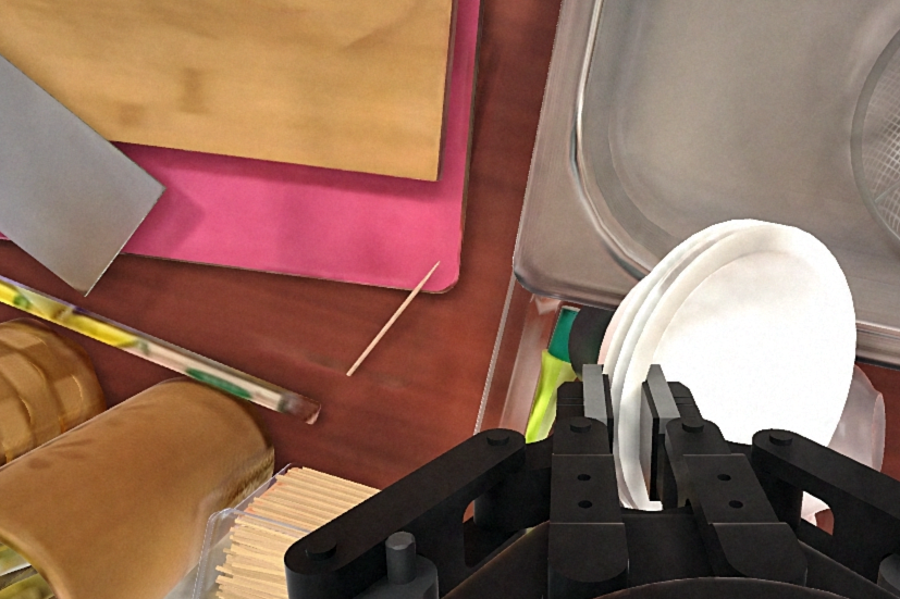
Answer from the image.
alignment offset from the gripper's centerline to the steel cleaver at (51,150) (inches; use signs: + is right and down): -11.0, -1.9
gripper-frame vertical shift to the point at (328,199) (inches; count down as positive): -0.8
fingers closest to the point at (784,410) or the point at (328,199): point at (784,410)
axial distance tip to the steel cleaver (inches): 8.3
